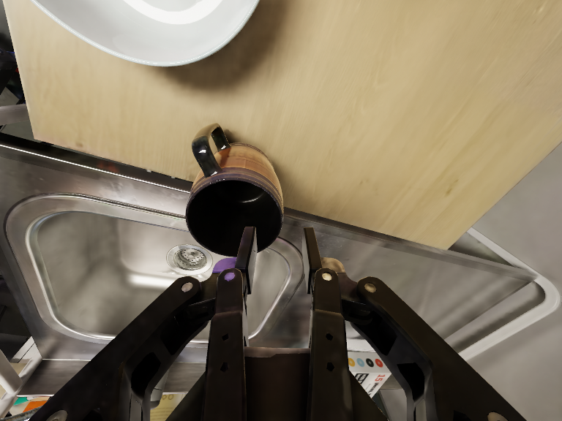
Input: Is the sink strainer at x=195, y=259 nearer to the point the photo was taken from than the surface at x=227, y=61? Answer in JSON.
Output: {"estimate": false}
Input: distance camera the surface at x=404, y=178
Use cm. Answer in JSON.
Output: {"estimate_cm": 30.1}
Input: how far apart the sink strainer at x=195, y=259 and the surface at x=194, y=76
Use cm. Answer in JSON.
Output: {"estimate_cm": 49.8}
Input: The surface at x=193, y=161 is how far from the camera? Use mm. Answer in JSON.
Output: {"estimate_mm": 252}
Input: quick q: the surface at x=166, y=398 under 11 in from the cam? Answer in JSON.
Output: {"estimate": false}
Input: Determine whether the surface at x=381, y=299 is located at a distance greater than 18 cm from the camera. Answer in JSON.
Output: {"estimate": false}
